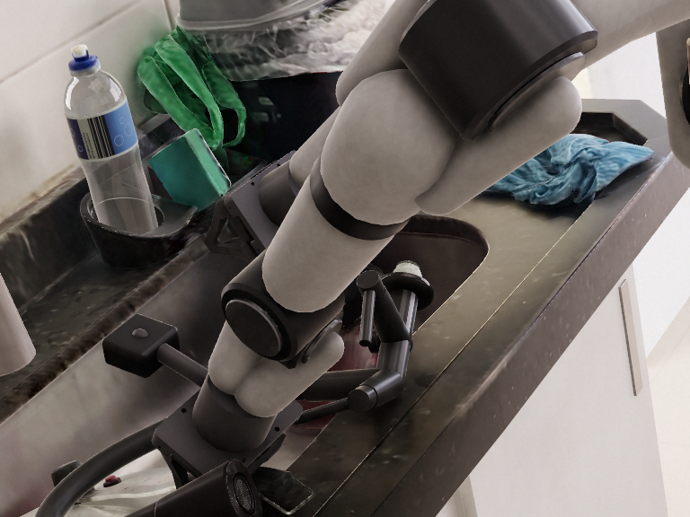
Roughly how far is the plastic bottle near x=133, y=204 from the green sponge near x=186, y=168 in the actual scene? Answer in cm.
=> 7 cm
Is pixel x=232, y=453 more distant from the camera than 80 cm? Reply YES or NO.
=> YES
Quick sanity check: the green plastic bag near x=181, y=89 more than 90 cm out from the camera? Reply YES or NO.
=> YES
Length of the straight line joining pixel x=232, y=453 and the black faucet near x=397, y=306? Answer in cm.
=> 23 cm
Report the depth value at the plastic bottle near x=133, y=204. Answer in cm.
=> 160 cm
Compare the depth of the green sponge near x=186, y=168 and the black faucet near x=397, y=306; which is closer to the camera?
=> the black faucet
